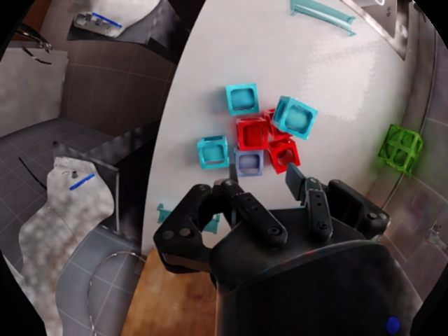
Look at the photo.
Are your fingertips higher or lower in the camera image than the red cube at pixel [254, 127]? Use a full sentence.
The fingertips are lower in the camera image.
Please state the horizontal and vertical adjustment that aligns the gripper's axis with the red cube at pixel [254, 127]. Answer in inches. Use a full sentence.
The alignment correction needed for the red cube at pixel [254, 127] in the gripper's frame is 0.3 inches right and 0.9 inches up.
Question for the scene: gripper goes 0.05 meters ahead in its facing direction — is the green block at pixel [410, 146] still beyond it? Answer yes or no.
Yes.
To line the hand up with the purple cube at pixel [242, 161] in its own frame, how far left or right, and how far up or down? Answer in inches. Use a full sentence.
The alignment correction needed for the purple cube at pixel [242, 161] in the end effector's frame is 0.3 inches left and 1.3 inches down.
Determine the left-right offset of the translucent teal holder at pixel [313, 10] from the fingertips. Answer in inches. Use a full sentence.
I need to move sideways to line up with the translucent teal holder at pixel [313, 10], and the move is 5.0 inches right.
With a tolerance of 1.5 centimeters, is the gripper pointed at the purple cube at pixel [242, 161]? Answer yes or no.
No.
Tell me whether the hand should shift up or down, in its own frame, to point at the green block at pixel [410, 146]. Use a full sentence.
To aim directly at the green block at pixel [410, 146], the end effector must shift, in its own frame, up.
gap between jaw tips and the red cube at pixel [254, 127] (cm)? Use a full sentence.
Distance from the claw tips to the red cube at pixel [254, 127] is estimated at 11.2 centimeters.
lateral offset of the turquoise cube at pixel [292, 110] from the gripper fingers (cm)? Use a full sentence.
Measured left/right from the fingertips, the turquoise cube at pixel [292, 110] sits 5.2 centimeters right.
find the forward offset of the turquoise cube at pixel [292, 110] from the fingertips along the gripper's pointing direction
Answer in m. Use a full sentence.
The axial distance from the jaws to the turquoise cube at pixel [292, 110] is 0.066 meters.
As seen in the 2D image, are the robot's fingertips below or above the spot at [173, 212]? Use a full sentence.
In the 2D image, the robot's fingertips are above the spot at [173, 212].
